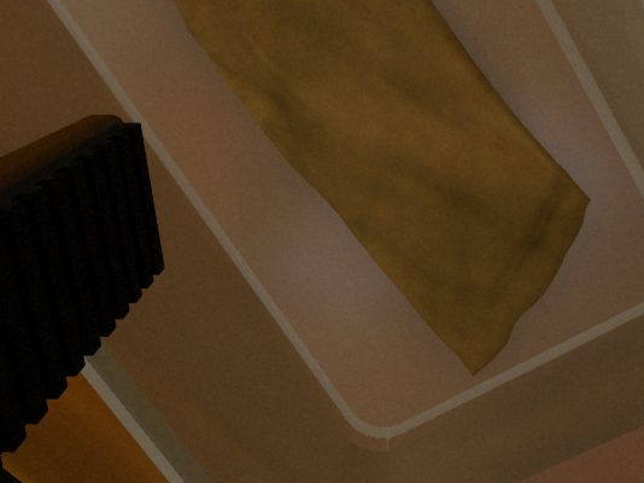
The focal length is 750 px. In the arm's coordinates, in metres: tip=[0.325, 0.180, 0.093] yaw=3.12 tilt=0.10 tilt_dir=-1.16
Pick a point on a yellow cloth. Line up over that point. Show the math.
Yellow cloth: at (392, 76)
Going straight down, the gripper lands at: (450, 126)
Offset right in the picture: about -0.010 m
Offset up in the picture: about 0.009 m
Picture right, in the arm's axes = (cos(yaw), sin(yaw)) = (cos(3.12), sin(3.12)) = (-1.000, 0.022)
Picture up, in the arm's axes = (-sin(yaw), cos(yaw)) = (-0.022, -1.000)
Move = offset right * picture right + offset up * picture up = -0.010 * (-1.000, 0.022) + 0.009 * (-0.022, -1.000) = (0.010, -0.009) m
New position = tip + move = (0.325, 0.180) + (0.010, -0.009) = (0.335, 0.171) m
Length of the move = sqrt(0.010^2 + (-0.009)^2) = 0.013 m
Already lined up (within 0.02 m)? 0.013 < 0.02, so yes
